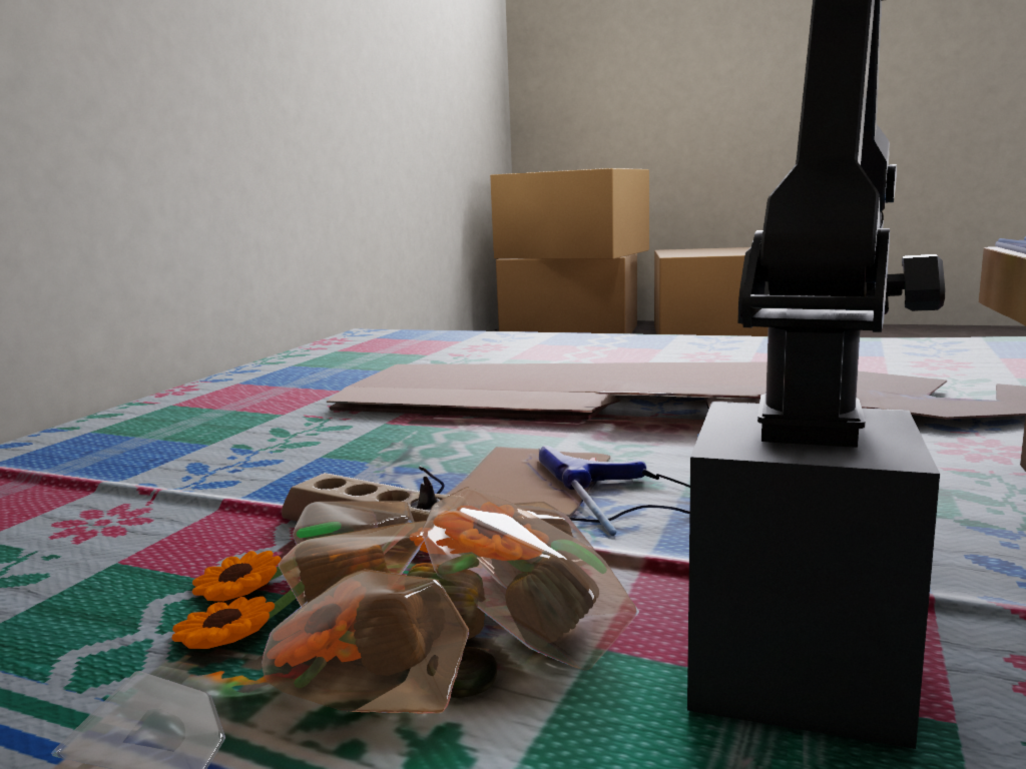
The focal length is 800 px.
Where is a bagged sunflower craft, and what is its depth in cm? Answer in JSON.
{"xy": [354, 639], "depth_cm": 57.6}
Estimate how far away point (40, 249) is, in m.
1.362
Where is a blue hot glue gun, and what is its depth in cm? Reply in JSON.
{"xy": [558, 461], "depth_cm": 97.8}
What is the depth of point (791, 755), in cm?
50.1
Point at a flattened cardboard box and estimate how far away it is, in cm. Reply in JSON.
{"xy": [462, 389], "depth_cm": 141.6}
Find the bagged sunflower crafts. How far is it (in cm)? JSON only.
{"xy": [482, 560], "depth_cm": 62.5}
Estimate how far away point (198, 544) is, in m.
0.851
